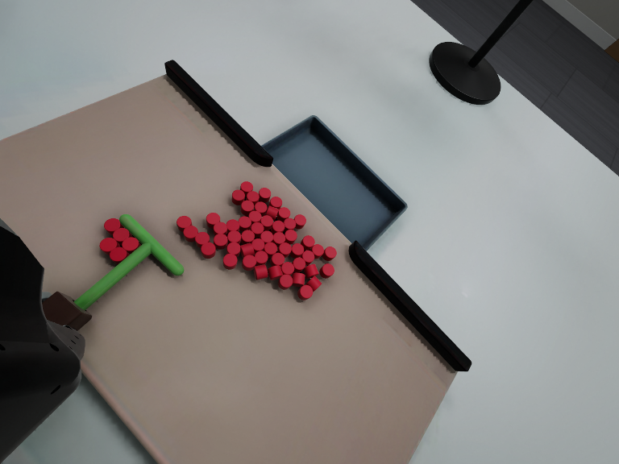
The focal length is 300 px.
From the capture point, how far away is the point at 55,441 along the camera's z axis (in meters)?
0.107

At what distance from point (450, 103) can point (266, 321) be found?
9.34 inches

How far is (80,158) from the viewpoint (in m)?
0.131

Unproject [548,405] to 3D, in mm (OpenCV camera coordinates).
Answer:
(133, 97, 165)

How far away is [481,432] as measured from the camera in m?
0.149

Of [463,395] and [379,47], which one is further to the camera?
[379,47]

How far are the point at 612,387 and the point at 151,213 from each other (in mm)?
279

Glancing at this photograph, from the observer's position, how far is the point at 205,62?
19.6cm

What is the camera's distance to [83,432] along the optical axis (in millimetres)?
110

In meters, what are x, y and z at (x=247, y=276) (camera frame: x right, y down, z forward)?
(-0.027, 0.020, 0.131)

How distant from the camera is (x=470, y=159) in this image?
0.230 m

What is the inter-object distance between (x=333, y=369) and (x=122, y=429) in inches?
3.31

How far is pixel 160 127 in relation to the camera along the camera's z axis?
148 millimetres

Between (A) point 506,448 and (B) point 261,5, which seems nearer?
(A) point 506,448

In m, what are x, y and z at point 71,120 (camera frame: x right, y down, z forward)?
(-0.110, -0.051, 0.137)

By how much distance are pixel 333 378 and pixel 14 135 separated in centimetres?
17.1

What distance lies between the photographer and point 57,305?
9.8 cm

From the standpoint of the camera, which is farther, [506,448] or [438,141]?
[438,141]

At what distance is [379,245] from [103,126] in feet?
0.507

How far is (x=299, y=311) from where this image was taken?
0.131 m

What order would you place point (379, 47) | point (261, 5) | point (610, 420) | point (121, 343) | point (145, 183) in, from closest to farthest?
point (121, 343) < point (145, 183) < point (610, 420) < point (261, 5) < point (379, 47)

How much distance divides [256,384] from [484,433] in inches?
4.79

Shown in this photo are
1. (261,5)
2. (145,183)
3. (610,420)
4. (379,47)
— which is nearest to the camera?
(145,183)
